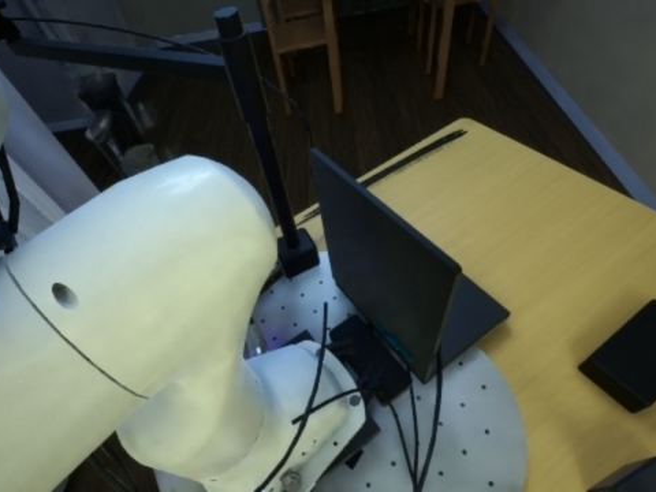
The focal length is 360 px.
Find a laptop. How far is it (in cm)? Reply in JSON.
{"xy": [358, 220], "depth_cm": 39.2}
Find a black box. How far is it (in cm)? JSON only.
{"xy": [625, 358], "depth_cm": 46.1}
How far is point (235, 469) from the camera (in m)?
0.332
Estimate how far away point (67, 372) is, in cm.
15.8
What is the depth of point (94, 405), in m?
0.168
